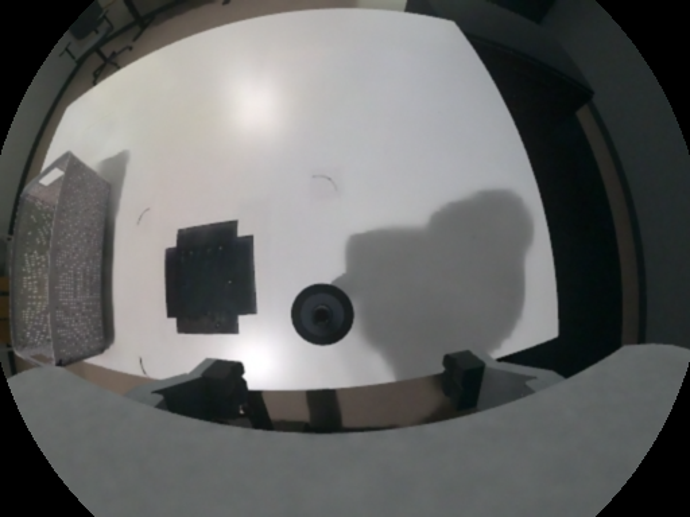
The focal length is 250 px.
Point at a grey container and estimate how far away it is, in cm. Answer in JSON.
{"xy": [76, 199], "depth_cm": 22.2}
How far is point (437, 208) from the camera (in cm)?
32.3
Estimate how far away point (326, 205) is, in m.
0.32
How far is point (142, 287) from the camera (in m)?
0.29
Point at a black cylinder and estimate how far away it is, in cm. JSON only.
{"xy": [322, 314], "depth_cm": 12.6}
